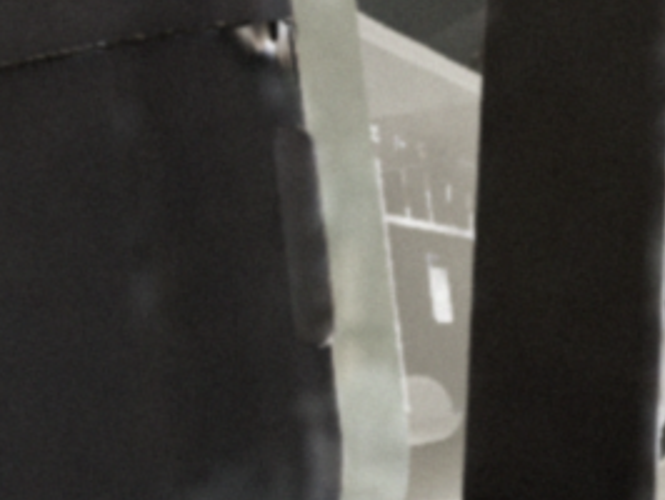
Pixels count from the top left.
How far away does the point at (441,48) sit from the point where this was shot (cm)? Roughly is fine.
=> around 54 centimeters
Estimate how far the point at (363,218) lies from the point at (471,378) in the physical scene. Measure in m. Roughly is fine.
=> around 0.10 meters
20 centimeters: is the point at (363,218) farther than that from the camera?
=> yes
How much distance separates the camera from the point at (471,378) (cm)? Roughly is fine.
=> around 16 centimeters
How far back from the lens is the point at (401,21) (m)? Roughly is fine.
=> around 0.55 meters
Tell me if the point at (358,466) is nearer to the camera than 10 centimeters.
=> no
